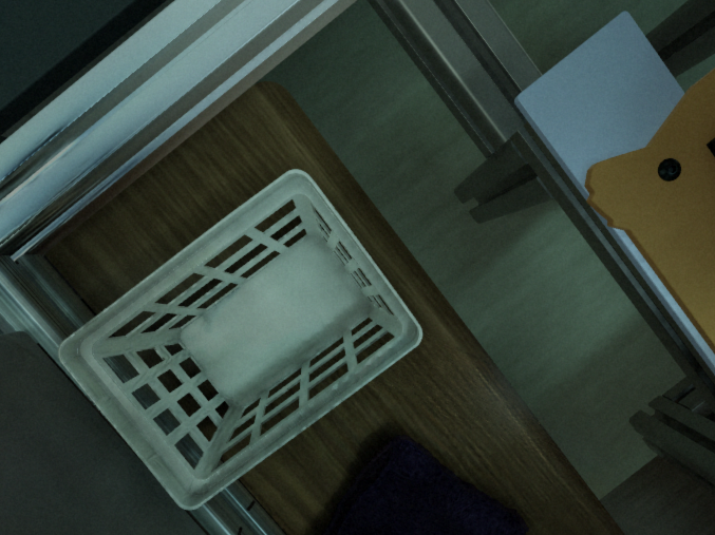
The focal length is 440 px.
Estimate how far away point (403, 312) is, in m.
0.222
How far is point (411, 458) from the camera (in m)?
0.271
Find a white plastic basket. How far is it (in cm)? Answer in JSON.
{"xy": [255, 331], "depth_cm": 27.3}
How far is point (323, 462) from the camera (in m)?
0.282
